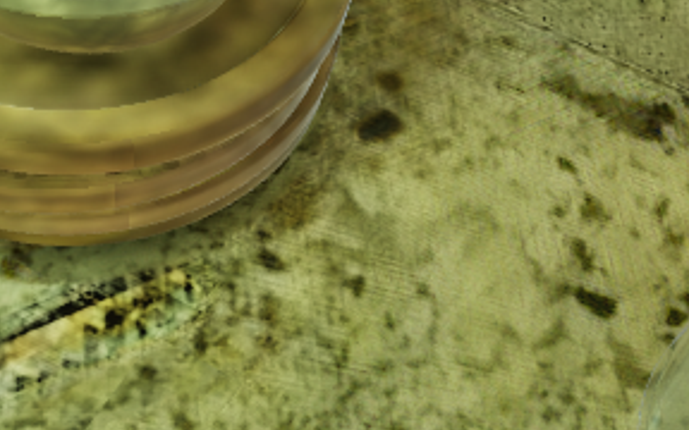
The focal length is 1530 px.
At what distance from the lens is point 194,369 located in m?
0.516

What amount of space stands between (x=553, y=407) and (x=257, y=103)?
5.68 inches

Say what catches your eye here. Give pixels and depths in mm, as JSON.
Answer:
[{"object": "wooden plate", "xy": [75, 192], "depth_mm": 484}]

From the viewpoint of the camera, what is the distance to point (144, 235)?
538mm

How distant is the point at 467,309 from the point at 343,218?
57 millimetres

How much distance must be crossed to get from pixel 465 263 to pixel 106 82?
14.6 centimetres

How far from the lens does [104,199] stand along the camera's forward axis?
49.1 cm

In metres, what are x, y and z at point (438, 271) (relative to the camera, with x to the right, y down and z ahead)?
(0.034, 0.020, 0.546)

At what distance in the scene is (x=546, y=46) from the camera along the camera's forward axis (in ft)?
2.005

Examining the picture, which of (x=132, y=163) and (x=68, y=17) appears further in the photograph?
(x=132, y=163)

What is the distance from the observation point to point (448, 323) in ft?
1.751

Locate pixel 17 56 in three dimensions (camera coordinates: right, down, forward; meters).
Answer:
(-0.103, -0.050, 0.490)

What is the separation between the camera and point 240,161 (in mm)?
518

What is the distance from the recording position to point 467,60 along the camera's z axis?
60.3 cm

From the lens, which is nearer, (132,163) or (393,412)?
(132,163)

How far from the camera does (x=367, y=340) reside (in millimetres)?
527

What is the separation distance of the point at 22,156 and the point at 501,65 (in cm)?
21.1

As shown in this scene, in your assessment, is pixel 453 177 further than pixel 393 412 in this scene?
Yes
